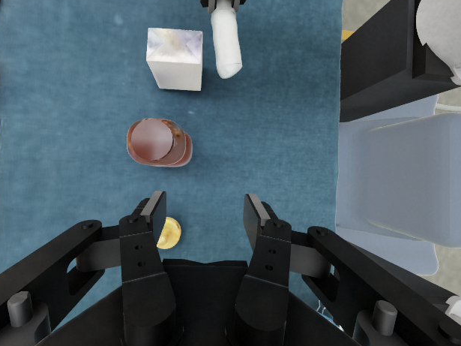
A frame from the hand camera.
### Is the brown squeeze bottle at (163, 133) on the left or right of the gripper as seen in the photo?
left

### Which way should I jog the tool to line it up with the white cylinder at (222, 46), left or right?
right

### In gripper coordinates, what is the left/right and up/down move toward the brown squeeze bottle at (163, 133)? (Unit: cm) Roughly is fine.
4 centimeters to the left, then 4 centimeters up

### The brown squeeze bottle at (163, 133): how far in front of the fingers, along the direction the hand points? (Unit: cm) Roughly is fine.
approx. 6 centimeters

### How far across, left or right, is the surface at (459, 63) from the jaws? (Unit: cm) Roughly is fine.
36 centimeters to the right

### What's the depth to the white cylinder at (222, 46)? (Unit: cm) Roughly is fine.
approx. 20 centimeters

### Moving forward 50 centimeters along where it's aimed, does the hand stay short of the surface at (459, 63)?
no

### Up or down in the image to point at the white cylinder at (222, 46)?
up

